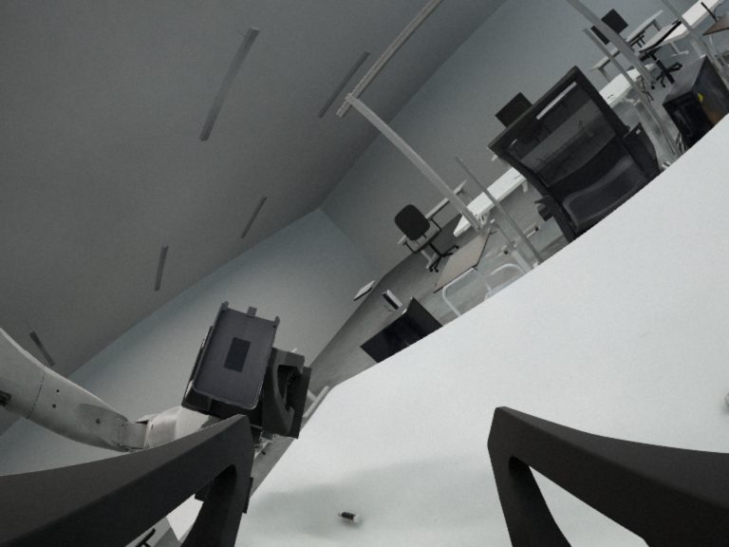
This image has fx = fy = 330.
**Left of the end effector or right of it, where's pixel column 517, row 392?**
Right.

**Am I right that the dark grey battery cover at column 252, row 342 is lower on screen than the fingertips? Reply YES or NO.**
NO.

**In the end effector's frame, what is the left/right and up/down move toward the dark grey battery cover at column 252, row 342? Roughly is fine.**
Left by 7 cm / down by 2 cm.

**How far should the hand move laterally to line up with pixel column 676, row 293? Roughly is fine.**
Right by 29 cm.

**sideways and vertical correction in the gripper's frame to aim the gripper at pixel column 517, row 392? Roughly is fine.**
Right by 17 cm / down by 13 cm.

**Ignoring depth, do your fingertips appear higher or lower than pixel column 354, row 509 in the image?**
Higher.

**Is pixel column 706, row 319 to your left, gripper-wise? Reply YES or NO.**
NO.

